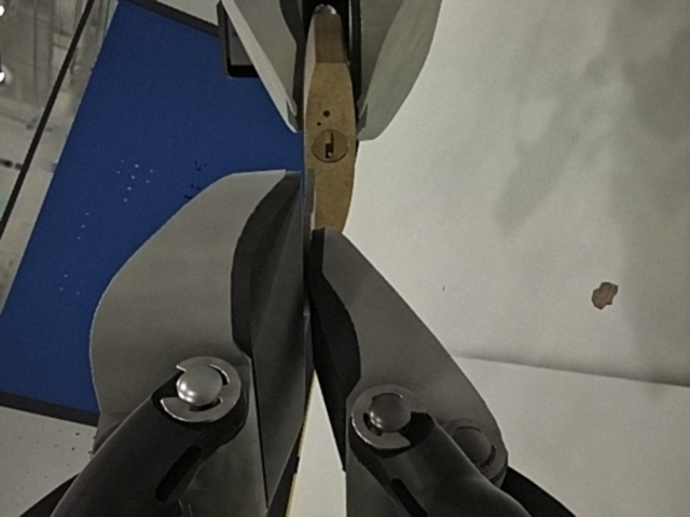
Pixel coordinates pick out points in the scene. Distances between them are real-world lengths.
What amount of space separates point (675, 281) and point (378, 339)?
7.46 inches

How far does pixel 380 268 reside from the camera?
0.539 meters

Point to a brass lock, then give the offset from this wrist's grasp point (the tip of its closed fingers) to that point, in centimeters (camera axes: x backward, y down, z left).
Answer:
(329, 83), offset (-2.1, -3.5, -0.3)

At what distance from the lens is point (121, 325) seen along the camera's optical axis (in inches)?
3.38

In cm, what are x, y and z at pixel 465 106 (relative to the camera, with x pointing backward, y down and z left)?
(-48.0, -10.3, -8.1)

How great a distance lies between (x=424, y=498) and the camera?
0.077 meters

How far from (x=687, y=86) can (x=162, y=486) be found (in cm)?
27.2

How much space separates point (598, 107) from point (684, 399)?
159 mm

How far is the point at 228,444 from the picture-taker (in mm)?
81

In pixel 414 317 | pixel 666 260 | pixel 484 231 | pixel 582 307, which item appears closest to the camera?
pixel 414 317

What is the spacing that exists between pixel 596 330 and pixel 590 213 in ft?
0.185

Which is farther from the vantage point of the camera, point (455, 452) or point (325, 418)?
point (325, 418)

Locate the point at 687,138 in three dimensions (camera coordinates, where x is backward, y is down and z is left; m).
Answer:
(-0.271, -0.046, -0.131)

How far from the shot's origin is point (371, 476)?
86mm

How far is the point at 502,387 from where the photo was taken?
32.1cm

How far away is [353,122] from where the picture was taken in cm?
15.9

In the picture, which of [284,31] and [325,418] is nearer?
[284,31]

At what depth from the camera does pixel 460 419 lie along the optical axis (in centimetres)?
9.2
